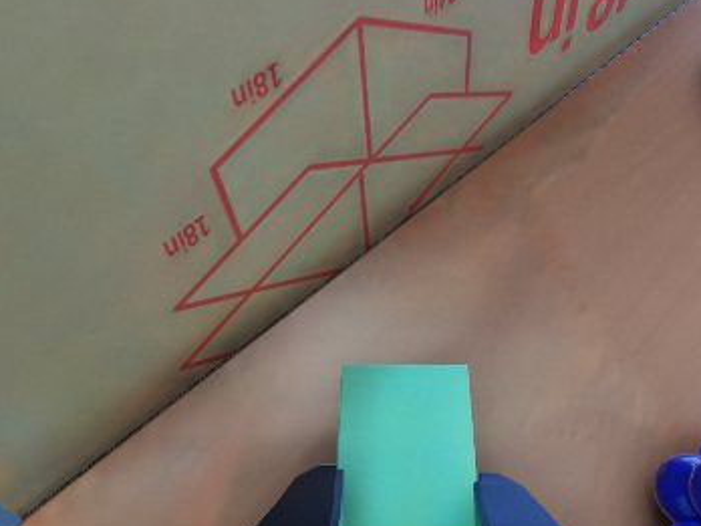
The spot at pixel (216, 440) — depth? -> Approx. 165 mm
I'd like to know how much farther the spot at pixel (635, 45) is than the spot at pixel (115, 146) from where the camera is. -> Approx. 140 mm
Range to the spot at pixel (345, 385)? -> Approx. 139 mm
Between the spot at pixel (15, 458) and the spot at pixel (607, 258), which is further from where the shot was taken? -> The spot at pixel (607, 258)
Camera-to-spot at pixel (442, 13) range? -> Approx. 171 mm
